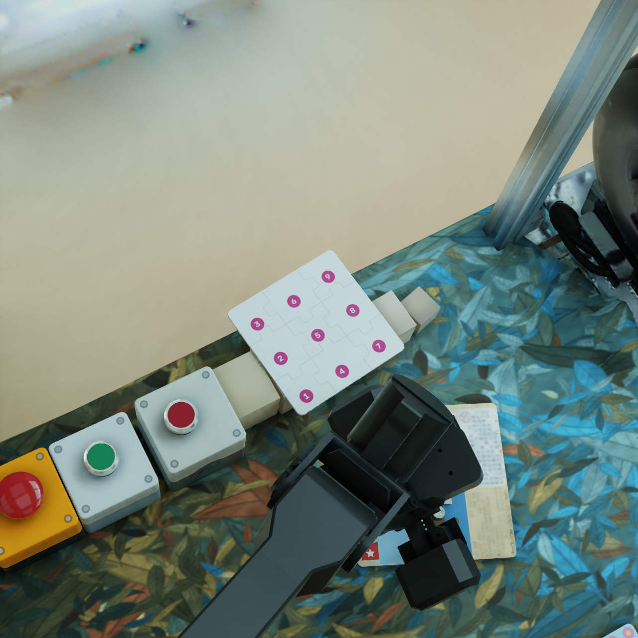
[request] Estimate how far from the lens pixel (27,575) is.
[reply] about 1019 mm
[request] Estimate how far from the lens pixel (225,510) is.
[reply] about 1051 mm
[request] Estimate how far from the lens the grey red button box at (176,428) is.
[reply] about 993 mm
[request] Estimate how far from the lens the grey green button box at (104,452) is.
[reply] about 987 mm
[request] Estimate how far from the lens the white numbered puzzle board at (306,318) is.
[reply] about 1076 mm
